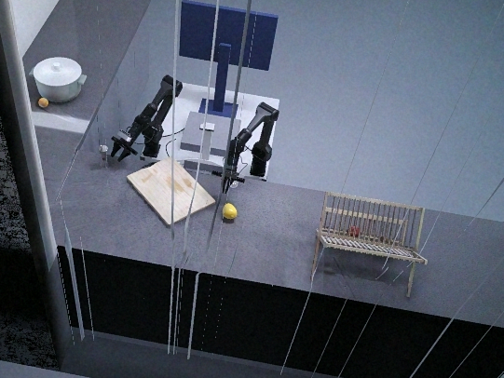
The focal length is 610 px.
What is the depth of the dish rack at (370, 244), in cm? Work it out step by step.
Real size ≈ 44.9 cm
Edges: (315, 235), (417, 252)
Apparent size = √((417 − 315)² + (252 − 235)²) = 103 px
Distance from the camera = focal length × real size / apparent size = 610 × 44.9 / 103 = 265.9 cm
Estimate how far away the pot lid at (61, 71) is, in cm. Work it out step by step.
Real size ≈ 25.3 cm
Edges: (33, 71), (80, 71)
Apparent size = 80 − 33 = 47 px
Distance from the camera = focal length × real size / apparent size = 610 × 25.3 / 47 = 328.4 cm
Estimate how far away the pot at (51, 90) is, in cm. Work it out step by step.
Real size ≈ 23.1 cm
Edges: (38, 90), (80, 87)
Apparent size = √((80 − 38)² + (90 − 87)²) = 42 px
Distance from the camera = focal length × real size / apparent size = 610 × 23.1 / 42 = 335.5 cm
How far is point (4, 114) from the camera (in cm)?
193.6
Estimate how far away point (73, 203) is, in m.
2.926
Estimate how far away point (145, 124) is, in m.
3.060
